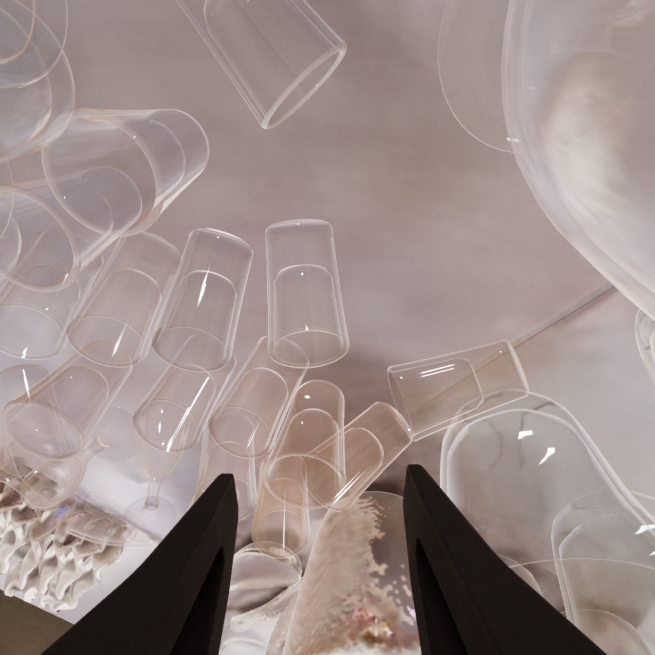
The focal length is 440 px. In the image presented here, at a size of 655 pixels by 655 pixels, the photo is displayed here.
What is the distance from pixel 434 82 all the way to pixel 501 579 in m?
0.14

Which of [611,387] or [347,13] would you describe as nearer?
[347,13]

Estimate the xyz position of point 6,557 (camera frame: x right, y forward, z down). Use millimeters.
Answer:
(-214, 292, 154)

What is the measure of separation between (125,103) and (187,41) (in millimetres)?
32

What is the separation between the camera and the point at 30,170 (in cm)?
17.5

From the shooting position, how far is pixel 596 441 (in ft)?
0.71

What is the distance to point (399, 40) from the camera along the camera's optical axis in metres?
0.14

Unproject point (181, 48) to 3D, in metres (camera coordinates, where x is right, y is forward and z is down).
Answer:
(-0.048, 0.146, -0.093)

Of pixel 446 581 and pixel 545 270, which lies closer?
pixel 446 581

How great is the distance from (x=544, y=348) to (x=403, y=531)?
4.49 inches

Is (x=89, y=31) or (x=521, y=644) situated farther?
(x=89, y=31)

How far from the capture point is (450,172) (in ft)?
0.51

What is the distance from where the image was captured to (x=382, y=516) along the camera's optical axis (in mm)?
229

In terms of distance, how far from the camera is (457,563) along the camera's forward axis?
0.215 feet

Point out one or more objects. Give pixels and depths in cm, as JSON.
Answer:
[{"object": "small clear glass", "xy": [295, 299], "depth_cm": 15.8}]

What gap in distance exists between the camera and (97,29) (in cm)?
14.6

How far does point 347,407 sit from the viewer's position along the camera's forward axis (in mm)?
220

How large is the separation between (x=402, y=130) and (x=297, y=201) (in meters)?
0.04
